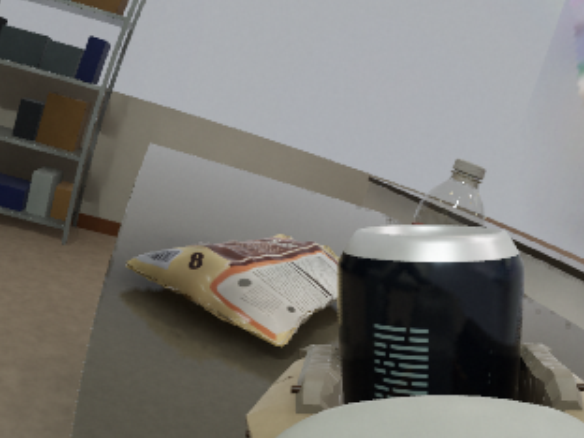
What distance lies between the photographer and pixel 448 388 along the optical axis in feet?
0.44

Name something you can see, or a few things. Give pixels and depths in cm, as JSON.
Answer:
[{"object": "chip bag", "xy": [306, 281], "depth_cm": 49.2}]

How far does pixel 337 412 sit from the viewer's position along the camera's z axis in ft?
0.23

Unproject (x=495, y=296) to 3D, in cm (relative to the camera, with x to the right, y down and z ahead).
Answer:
(6.0, 2.3, 13.5)

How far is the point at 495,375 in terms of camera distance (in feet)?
0.45

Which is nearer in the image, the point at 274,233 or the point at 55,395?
the point at 274,233

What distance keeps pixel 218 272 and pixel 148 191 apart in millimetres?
503

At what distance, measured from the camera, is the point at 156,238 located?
0.61 m

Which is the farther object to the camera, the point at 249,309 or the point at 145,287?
the point at 145,287

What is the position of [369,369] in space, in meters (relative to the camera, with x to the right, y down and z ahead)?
(0.023, 0.047, 0.146)

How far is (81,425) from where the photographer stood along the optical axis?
232 mm

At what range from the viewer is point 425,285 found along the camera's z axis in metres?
0.14

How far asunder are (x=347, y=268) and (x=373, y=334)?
0.02 metres

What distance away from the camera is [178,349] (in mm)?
354

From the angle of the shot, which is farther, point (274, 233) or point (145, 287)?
point (274, 233)

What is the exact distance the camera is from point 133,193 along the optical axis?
81.7 cm

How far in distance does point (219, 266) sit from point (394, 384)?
0.30 meters

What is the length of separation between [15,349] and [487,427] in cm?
195.3
